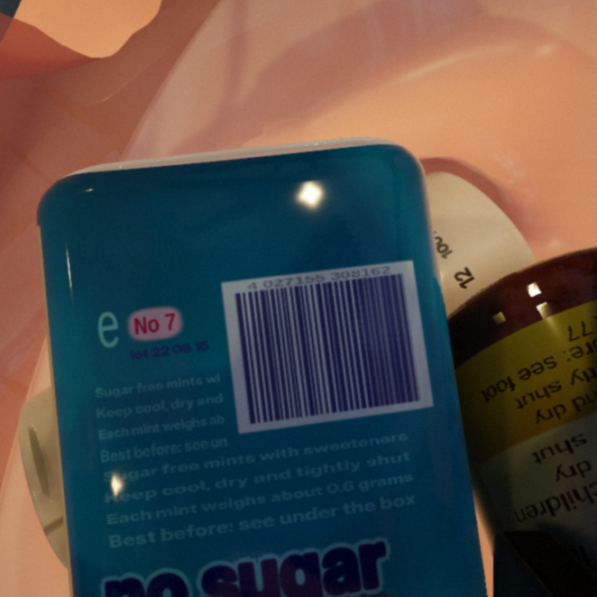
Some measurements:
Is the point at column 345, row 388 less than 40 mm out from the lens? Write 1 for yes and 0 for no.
0
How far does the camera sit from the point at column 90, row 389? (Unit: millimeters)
65 mm.
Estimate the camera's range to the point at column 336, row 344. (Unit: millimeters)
67 mm.
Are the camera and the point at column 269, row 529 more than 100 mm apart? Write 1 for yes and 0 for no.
0
